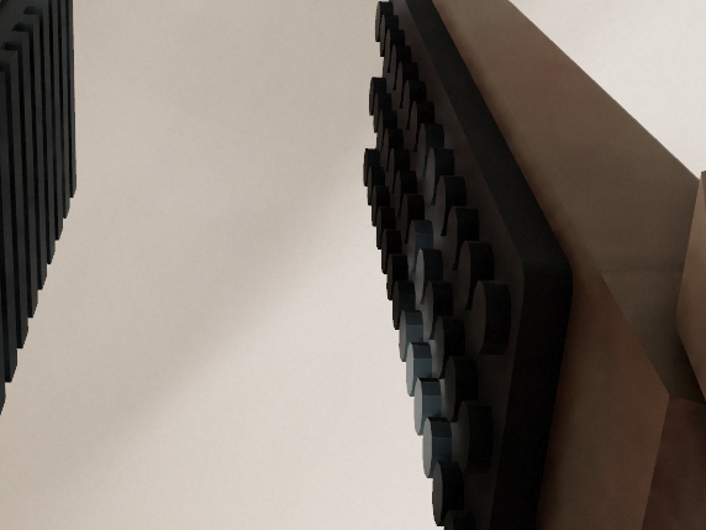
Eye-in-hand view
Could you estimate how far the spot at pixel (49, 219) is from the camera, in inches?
Around 3.5 in.

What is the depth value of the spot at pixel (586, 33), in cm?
Around 30.8 cm.

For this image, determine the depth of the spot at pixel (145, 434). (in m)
Around 0.232 m.

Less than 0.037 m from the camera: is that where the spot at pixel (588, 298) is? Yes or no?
No.

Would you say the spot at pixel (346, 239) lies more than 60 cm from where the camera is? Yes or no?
No.

